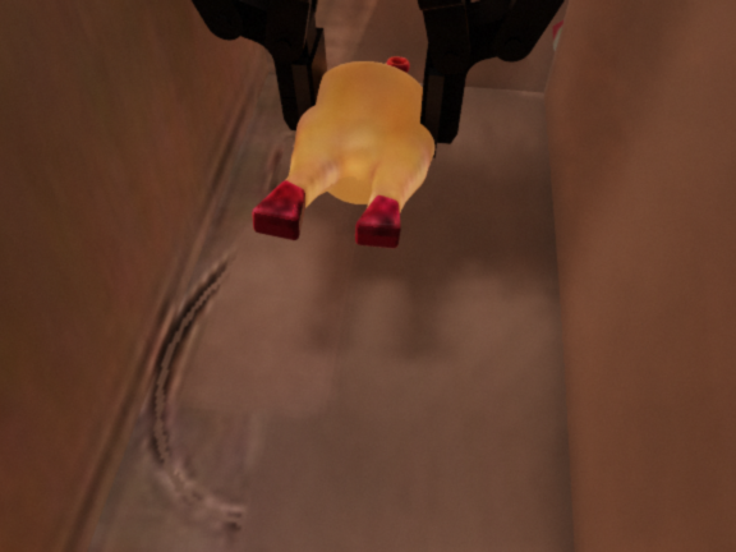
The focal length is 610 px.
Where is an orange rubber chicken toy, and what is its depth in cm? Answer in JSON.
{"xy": [368, 164], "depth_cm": 19.8}
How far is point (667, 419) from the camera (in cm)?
13.0
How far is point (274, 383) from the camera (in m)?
0.22
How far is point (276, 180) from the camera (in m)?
0.28
